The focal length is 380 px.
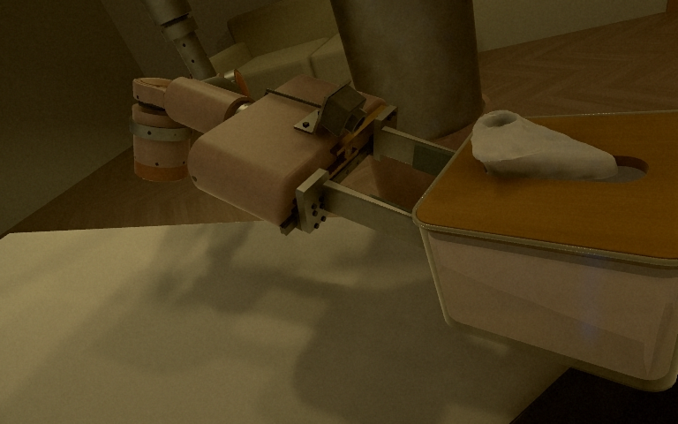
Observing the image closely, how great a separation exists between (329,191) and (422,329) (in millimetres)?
130

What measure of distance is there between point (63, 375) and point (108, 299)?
100 millimetres

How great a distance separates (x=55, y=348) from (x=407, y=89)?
476 millimetres

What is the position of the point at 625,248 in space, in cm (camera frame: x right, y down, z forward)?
(10.4, 1.3, 13.7)

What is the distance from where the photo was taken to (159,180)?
386 millimetres

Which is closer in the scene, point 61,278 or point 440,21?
point 440,21

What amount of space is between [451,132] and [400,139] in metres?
0.198

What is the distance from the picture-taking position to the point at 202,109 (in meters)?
0.318

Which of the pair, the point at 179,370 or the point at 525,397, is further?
the point at 179,370

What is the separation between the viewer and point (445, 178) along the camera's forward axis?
21.3 centimetres

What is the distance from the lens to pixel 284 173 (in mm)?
237

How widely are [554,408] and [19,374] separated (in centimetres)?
48.4

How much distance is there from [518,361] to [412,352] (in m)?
0.069

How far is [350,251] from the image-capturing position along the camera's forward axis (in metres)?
0.384

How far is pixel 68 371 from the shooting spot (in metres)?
0.368

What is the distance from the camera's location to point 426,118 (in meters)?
0.441

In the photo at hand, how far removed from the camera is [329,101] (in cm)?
23.7

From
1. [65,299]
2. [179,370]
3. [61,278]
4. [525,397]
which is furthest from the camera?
[61,278]

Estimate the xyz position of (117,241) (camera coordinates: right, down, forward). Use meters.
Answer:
(-0.335, 0.045, 0.571)

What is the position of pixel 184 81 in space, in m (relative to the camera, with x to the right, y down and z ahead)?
(-0.139, -0.117, 0.339)

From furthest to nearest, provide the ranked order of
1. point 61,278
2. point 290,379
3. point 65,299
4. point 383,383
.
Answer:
point 61,278 → point 65,299 → point 290,379 → point 383,383

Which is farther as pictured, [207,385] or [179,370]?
[179,370]

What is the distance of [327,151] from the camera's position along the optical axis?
261 millimetres
